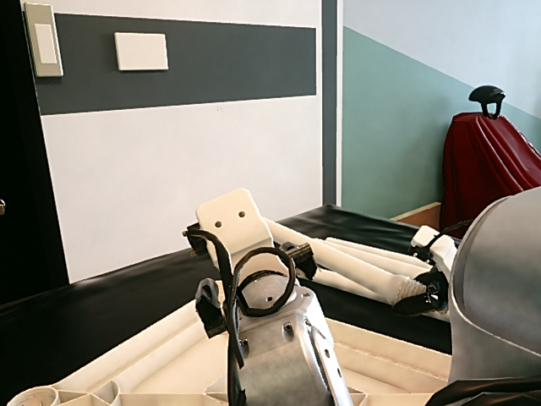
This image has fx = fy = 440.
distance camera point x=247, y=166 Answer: 1293 millimeters.
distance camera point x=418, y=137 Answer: 1838 millimeters.
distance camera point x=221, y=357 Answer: 676 millimeters.
